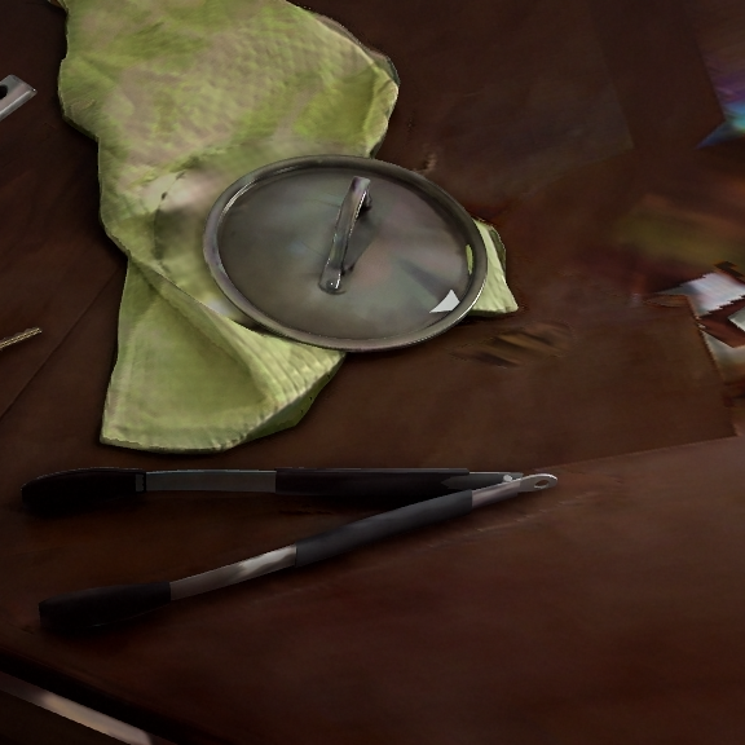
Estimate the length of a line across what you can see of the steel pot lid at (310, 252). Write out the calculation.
True span: about 19.4 cm
Edges: (203, 252), (486, 252)
Apparent span = 486 - 203 = 283 px
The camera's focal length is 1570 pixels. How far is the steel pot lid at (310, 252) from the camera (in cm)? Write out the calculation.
Distance = focal length * true span / apparent span = 1570 * 19.4 / 283 = 107.6 cm
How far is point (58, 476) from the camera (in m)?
0.891
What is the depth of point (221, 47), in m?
1.207
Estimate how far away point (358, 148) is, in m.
1.144
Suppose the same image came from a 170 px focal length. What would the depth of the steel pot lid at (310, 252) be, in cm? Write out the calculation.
Distance = focal length * true span / apparent span = 170 * 19.4 / 283 = 11.7 cm
